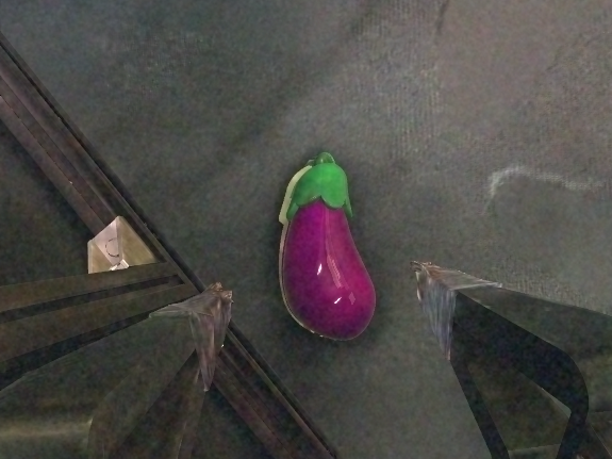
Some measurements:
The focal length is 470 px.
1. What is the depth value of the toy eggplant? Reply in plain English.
Roughly 19.3 cm.
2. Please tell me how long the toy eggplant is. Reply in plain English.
7.8 cm end to end.
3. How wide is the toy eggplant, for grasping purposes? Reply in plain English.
Roughly 3.5 cm.
